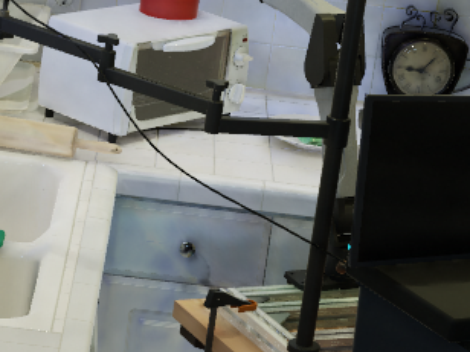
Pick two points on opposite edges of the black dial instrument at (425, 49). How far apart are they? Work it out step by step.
Actual size ~ 18.1 cm
Opposite edges: (381, 49), (468, 49)
Apparent size = 468 - 381 = 87 px
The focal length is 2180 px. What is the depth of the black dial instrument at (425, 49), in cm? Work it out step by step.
Distance from the camera = focal length * actual size / apparent size = 2180 * 18.1 / 87 = 453.5 cm
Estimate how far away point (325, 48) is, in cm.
378.7
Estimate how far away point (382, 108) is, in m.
3.286
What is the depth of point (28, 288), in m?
3.638
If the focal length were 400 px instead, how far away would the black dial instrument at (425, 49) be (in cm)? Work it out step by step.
Distance from the camera = focal length * actual size / apparent size = 400 * 18.1 / 87 = 83.2 cm
